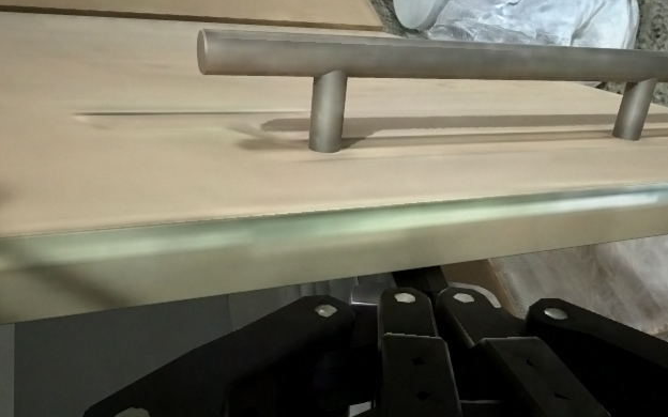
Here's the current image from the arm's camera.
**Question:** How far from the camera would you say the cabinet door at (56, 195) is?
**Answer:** 119mm

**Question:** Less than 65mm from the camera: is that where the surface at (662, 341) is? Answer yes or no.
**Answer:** no

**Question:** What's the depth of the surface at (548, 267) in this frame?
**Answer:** 777mm

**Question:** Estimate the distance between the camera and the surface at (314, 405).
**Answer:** 119mm

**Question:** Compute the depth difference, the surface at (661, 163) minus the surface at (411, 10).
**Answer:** -870mm

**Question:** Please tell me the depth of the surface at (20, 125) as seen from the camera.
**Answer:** 162mm

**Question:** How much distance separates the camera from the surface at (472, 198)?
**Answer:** 142mm

